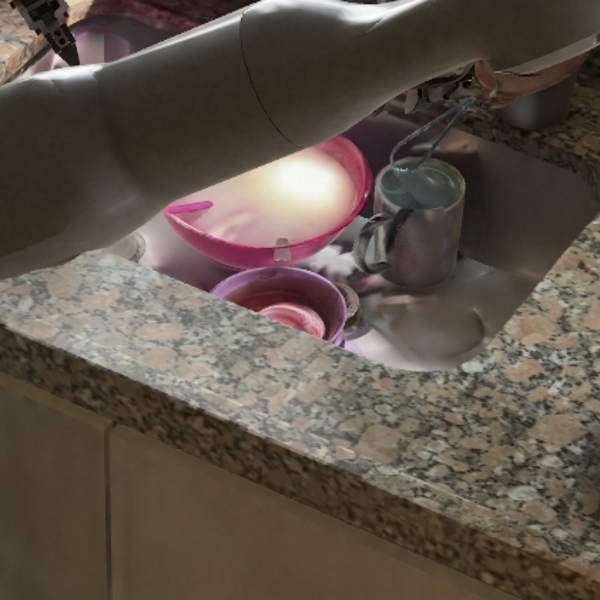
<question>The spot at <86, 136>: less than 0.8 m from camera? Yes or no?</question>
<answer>no</answer>
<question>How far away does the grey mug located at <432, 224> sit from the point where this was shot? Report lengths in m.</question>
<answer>Estimated at 2.47 m.</answer>
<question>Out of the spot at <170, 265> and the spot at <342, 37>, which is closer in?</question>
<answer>the spot at <342, 37></answer>
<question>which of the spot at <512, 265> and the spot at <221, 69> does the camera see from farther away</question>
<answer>That would be the spot at <512, 265>.</answer>
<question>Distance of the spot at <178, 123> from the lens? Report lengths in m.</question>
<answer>Roughly 1.62 m from the viewpoint.</answer>
